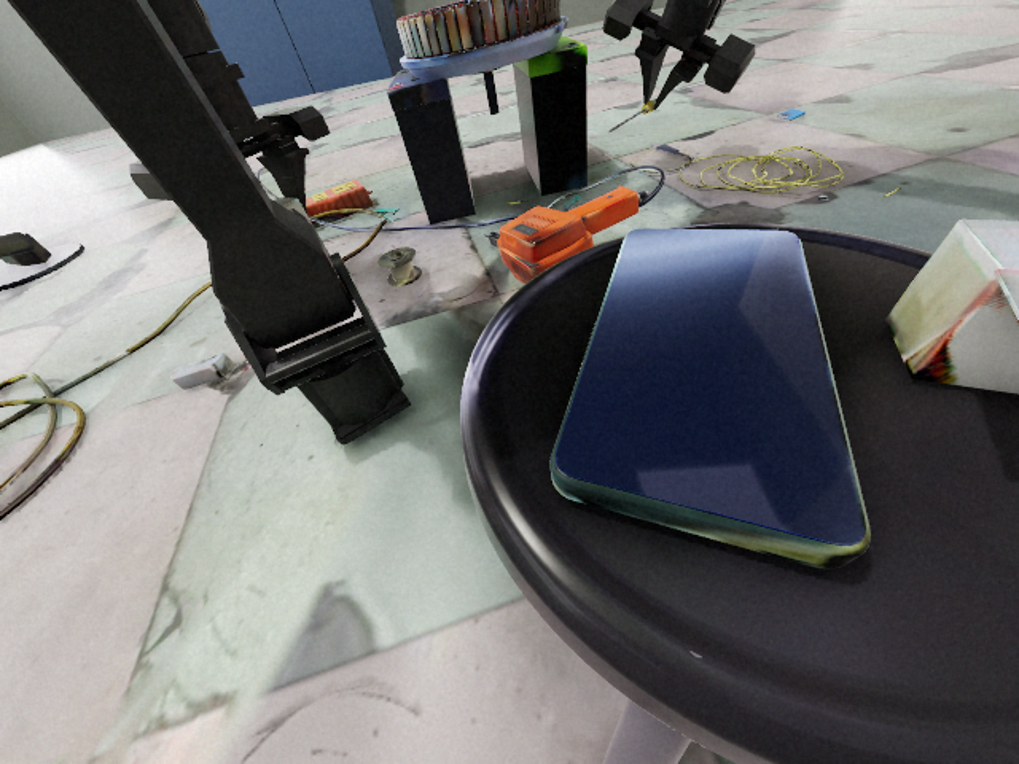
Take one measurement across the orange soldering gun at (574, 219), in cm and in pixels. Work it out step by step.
True span ≈ 16.5 cm
Edge pixels: (503, 260), (630, 189)
Span in the image = √((630 − 503)² + (260 − 189)²) = 145 px
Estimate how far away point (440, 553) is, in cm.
23.8
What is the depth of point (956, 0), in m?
1.058
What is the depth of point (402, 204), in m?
0.667
